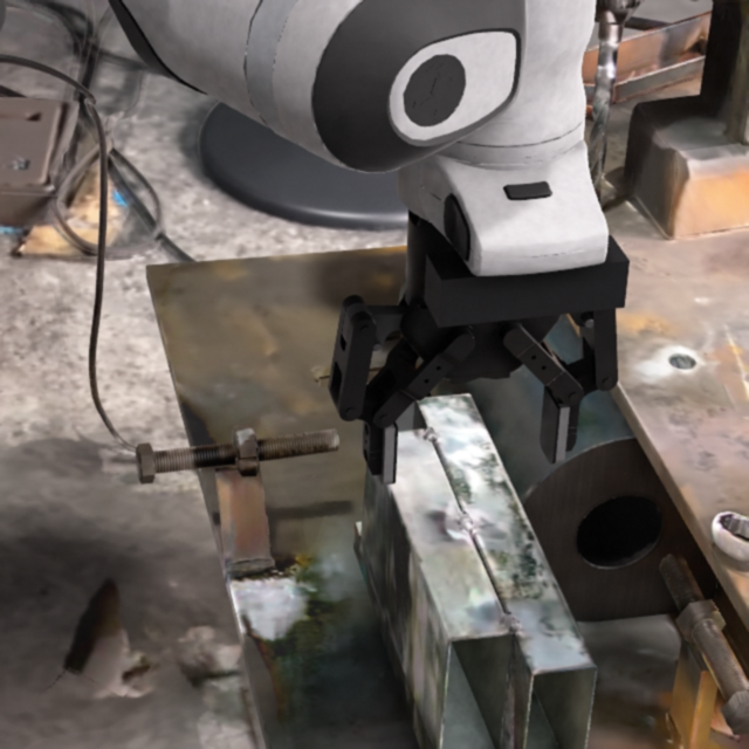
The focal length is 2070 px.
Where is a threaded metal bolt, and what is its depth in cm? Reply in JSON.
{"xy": [184, 457], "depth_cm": 136.4}
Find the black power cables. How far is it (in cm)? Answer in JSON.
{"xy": [78, 177], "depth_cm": 267.3}
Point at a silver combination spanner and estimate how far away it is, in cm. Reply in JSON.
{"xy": [720, 534], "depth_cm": 112.7}
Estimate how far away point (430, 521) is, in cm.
122.5
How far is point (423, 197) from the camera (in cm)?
96.6
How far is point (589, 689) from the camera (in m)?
1.14
